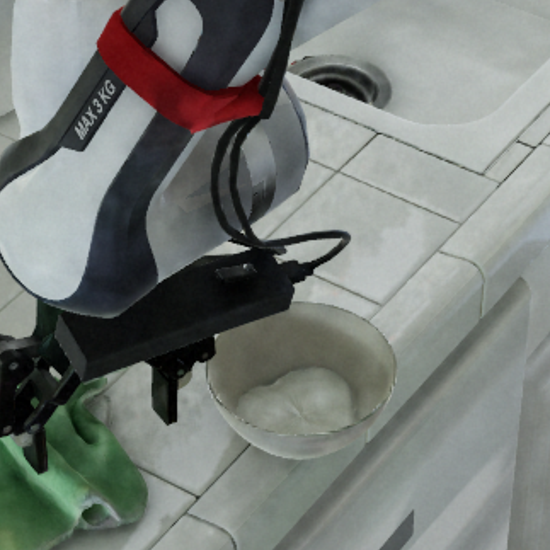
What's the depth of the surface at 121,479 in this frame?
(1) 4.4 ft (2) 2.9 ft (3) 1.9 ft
(1) 4.4 ft
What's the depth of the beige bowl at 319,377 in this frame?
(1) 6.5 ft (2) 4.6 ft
(2) 4.6 ft
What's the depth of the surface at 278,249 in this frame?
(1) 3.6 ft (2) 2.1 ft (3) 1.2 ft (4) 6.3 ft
(1) 3.6 ft
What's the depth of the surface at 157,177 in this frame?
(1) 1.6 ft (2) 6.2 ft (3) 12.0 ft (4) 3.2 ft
(4) 3.2 ft
